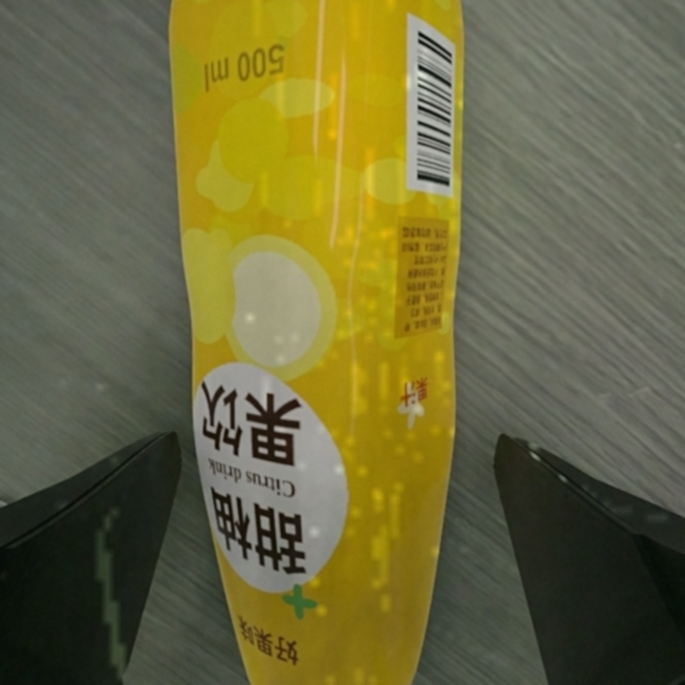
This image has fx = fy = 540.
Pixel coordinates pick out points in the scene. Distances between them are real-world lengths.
distance between point <634, 468> and point <177, 530> - 5.9 inches.
estimated depth of point <115, 138> - 6.4 inches.
point <10, 196> camera range - 6.6 inches.
further back: point <37, 284> or point <319, 185> - Point <37, 284>.
point <634, 468> depth value - 6.7 inches.
